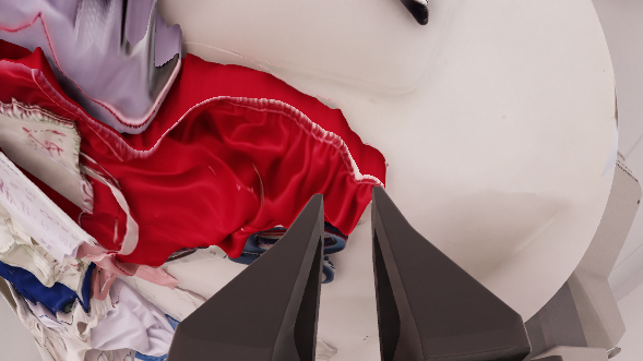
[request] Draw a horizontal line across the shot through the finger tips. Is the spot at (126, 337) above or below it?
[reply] Below
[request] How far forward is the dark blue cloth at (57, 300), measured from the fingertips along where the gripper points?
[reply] 2.0 inches
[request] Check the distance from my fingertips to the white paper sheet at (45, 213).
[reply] 10.2 inches
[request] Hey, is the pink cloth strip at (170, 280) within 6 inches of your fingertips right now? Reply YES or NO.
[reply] NO
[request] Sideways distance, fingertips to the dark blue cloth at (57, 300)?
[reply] Left by 14.2 inches
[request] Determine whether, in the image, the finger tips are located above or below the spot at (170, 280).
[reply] Above
